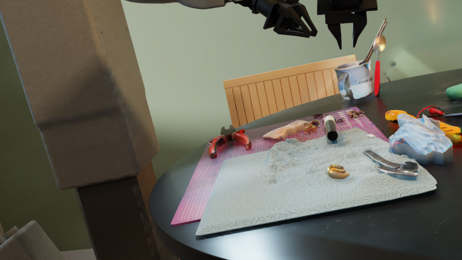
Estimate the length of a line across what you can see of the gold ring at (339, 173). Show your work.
Actual span ~ 2.3 cm
Opposite edges: (329, 173), (349, 173)
Apparent span = 349 - 329 = 20 px
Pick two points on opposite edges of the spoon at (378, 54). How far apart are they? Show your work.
Actual span ~ 11.1 cm
Opposite edges: (374, 84), (381, 34)
Apparent span = sqrt((381 - 374)**2 + (84 - 34)**2) = 50 px
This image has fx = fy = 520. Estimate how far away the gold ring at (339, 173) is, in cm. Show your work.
Depth = focal length * actual span / apparent span = 520 * 2.3 / 20 = 59.8 cm
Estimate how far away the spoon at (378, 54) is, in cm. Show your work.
Depth = focal length * actual span / apparent span = 520 * 11.1 / 50 = 115.4 cm
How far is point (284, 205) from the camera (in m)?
0.591
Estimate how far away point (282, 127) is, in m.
0.937
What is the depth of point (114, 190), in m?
0.947
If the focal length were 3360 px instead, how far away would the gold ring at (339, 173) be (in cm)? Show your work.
Depth = focal length * actual span / apparent span = 3360 * 2.3 / 20 = 386.4 cm
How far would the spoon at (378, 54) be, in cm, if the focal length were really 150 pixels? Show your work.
Depth = focal length * actual span / apparent span = 150 * 11.1 / 50 = 33.3 cm
